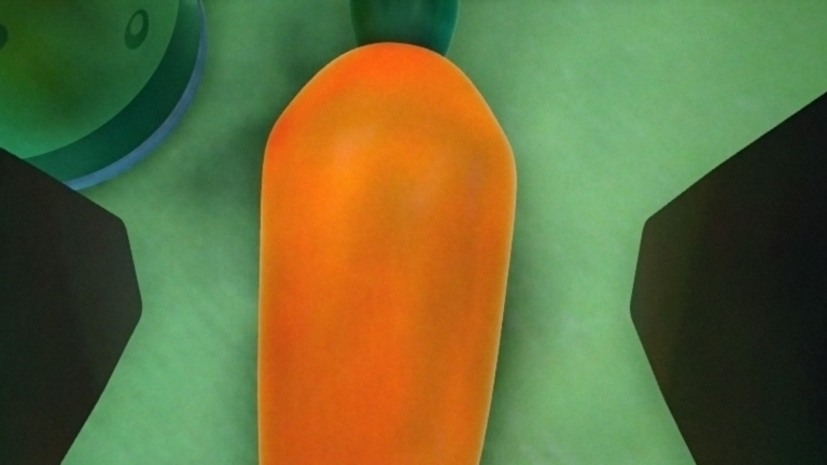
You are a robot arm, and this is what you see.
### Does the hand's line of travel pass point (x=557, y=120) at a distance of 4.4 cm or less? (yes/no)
Yes.

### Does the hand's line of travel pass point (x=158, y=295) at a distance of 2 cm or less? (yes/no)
No.

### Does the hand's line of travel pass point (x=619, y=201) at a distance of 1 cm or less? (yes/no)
No.

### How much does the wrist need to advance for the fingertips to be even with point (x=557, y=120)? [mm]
33

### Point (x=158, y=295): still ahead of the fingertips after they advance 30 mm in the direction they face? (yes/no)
No.

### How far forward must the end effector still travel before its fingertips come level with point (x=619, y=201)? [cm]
2.4

